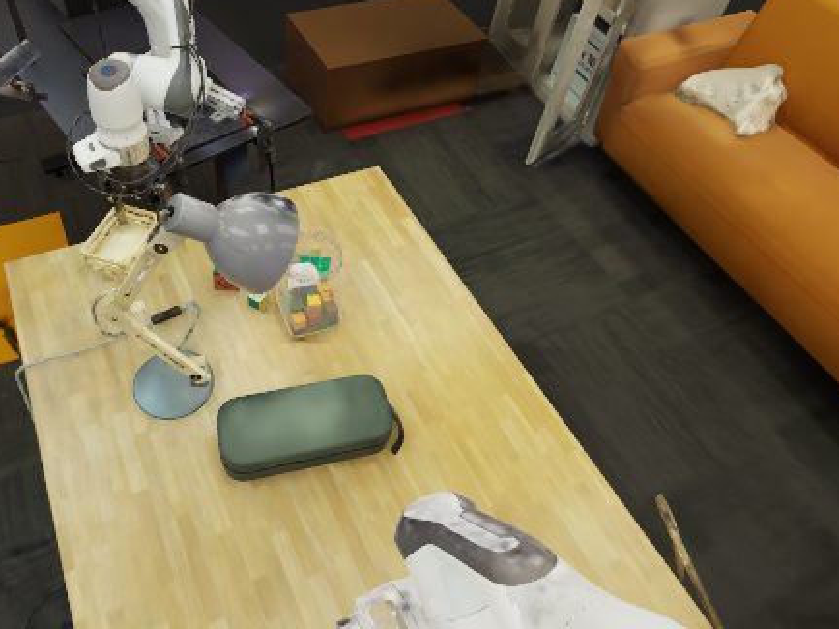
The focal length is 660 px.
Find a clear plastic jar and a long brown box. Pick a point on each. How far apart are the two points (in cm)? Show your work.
Clear plastic jar: pixel (316, 295), depth ≈ 126.0 cm
Long brown box: pixel (410, 62), depth ≈ 286.4 cm
Gap in the image plane ≈ 96.4 cm
Depth gap = 286.4 - 126.0 = 160.4 cm
Straight-line distance = sqrt(gap in the image plane^2 + depth gap^2) = sqrt(96.4^2 + 160.4^2) = 187.1 cm
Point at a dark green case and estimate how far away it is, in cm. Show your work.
Position in the image: (350, 432)
Opposite edges: (218, 443), (395, 410)
Apparent span = sqrt((395 - 218)^2 + (443 - 410)^2) = 180 px
Actual span ≈ 31.4 cm
Distance = focal length * actual span / apparent span = 660 * 31.4 / 180 = 115.1 cm
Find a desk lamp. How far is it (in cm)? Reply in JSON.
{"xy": [254, 239], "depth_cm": 89.8}
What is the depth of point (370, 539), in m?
1.11
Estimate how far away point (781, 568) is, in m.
1.86
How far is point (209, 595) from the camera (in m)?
1.03
